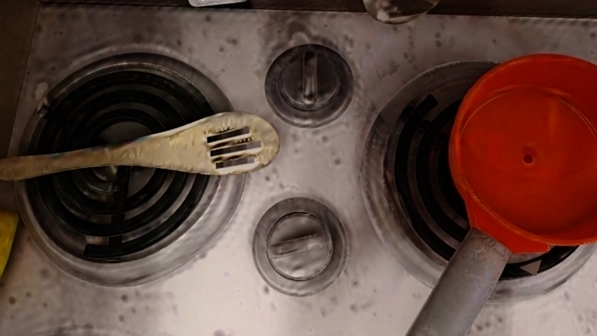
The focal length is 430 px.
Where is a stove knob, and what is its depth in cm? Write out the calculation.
Position in the image: (305, 240)
Opposite edges: (276, 223), (322, 269)
Span in pixels = √((322 - 276)² + (269 - 223)²) = 65 px
Actual span ≈ 3.5 cm
Depth = focal length · actual span / span in pixels = 430 · 3.5 / 65 = 23.2 cm
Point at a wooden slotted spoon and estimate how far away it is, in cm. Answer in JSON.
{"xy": [177, 149], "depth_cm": 23.2}
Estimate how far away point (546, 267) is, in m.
0.213
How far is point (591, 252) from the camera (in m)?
0.223
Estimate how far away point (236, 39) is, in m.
0.269
